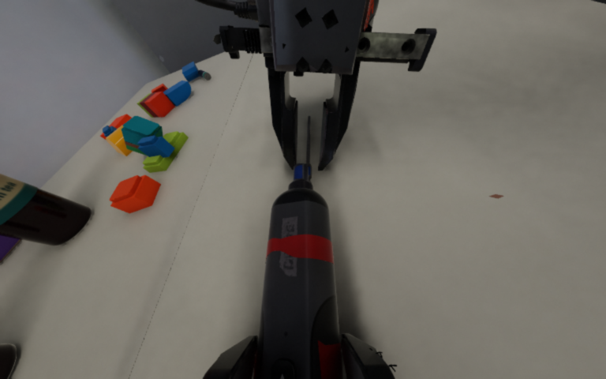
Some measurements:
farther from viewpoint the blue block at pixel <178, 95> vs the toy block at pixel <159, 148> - the blue block
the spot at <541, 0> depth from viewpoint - 0.192 meters
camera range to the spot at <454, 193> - 0.111 meters
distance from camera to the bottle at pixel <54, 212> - 0.192 meters
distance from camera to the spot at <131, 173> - 0.255 meters
